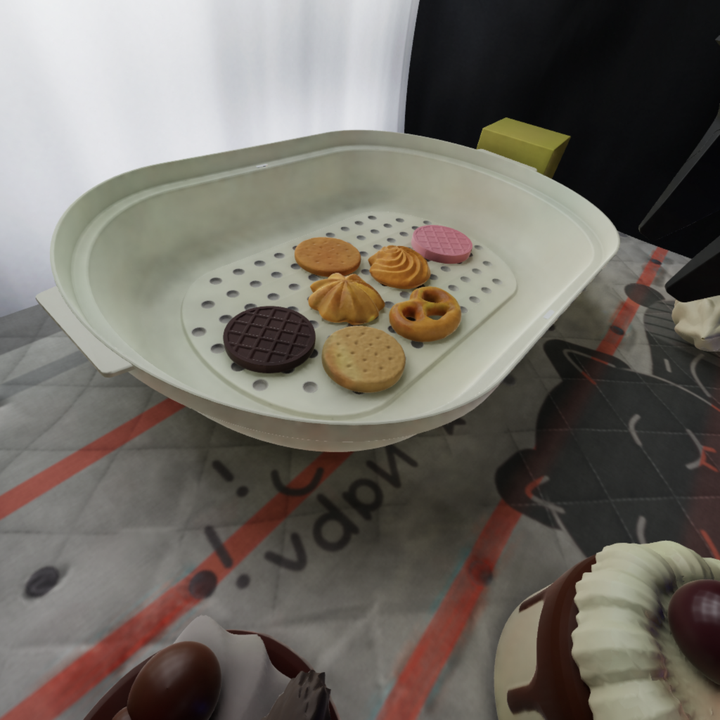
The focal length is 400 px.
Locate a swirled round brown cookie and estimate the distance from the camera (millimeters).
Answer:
(413, 274), 250 millimeters

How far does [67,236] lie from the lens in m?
0.170

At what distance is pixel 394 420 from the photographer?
0.116 meters

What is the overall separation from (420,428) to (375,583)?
0.057m

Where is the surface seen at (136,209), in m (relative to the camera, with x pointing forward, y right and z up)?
(0.213, -0.119, 0.081)

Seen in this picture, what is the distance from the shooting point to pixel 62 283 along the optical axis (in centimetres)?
14.4

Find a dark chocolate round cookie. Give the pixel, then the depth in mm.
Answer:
(261,350), 190 mm

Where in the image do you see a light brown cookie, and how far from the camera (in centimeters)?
(370, 363), 19.0 centimeters

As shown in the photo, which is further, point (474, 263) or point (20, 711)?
point (474, 263)

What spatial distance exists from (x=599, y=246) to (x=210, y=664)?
27.3cm

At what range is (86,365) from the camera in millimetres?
184

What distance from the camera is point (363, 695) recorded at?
0.374 feet

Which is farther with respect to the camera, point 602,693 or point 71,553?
point 71,553

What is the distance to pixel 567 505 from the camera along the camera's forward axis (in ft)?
0.540

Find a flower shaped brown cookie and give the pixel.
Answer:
(346, 299)

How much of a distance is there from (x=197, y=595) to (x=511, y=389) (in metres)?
0.165

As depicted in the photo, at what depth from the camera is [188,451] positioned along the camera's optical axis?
0.526 ft

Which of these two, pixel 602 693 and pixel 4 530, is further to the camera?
pixel 4 530

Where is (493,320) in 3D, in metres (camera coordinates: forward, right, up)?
(0.243, 0.081, 0.024)

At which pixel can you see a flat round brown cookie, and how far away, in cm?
[343,256], 26.1 cm

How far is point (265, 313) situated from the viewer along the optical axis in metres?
0.210

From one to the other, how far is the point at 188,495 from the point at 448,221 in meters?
0.284

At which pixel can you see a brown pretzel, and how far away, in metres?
(427, 331), 0.214 metres
